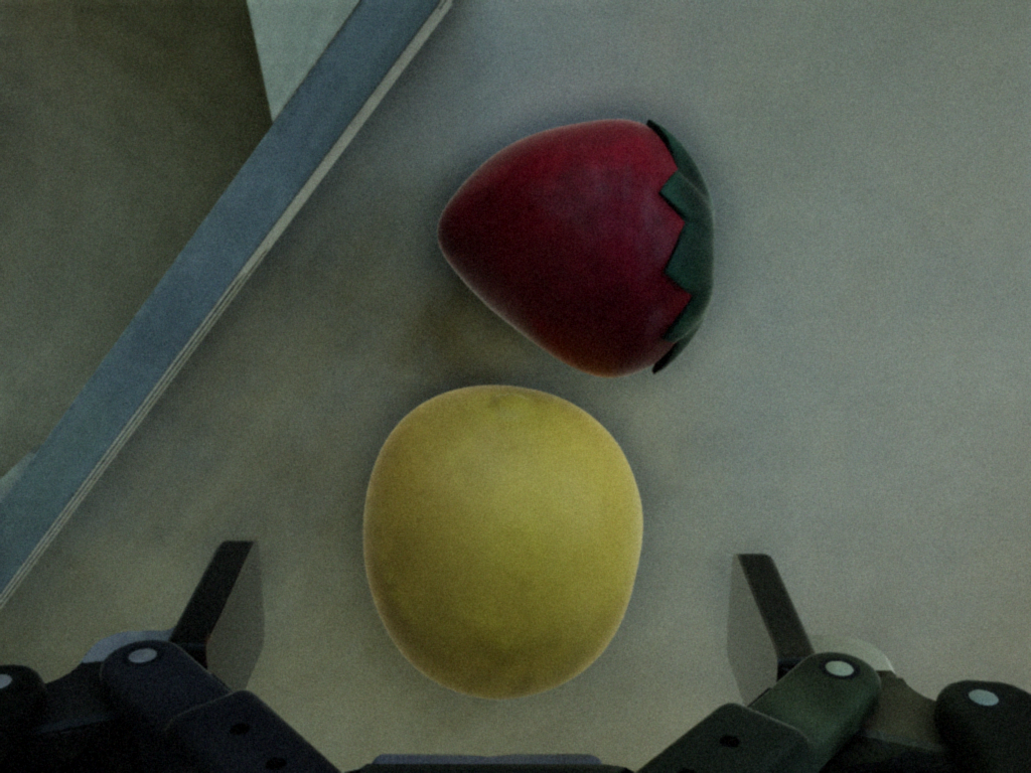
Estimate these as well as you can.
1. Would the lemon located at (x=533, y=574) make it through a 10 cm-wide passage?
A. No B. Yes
B.
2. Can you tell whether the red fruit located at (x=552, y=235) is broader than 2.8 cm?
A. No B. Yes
B.
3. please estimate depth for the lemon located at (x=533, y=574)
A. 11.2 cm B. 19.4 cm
B.
